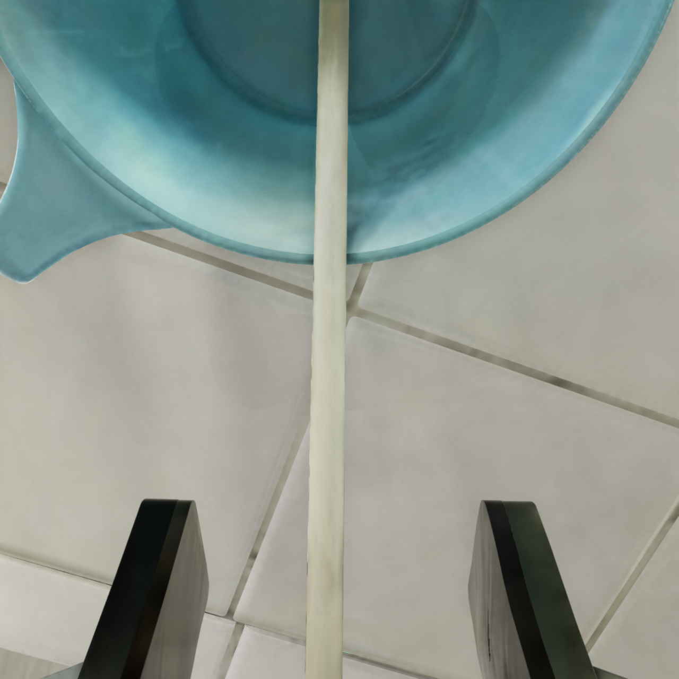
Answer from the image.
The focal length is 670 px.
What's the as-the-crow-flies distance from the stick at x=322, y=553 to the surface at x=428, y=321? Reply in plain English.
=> The direct distance between the stick at x=322, y=553 and the surface at x=428, y=321 works out to 95 millimetres.
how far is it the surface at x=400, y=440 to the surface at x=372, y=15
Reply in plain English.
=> The surface at x=400, y=440 and the surface at x=372, y=15 are 109 millimetres apart.
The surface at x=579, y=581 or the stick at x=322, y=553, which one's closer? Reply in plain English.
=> For the stick at x=322, y=553 versus the surface at x=579, y=581, closer to the camera is the stick at x=322, y=553.
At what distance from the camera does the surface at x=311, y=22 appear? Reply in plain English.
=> Judging by eye, the surface at x=311, y=22 is 146 millimetres from the camera.
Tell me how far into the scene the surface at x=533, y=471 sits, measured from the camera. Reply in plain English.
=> The distance between the lens and the surface at x=533, y=471 is 193 millimetres.
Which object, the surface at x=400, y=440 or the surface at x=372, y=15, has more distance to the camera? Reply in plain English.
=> Between the surface at x=400, y=440 and the surface at x=372, y=15, the more distant from the lens is the surface at x=400, y=440.
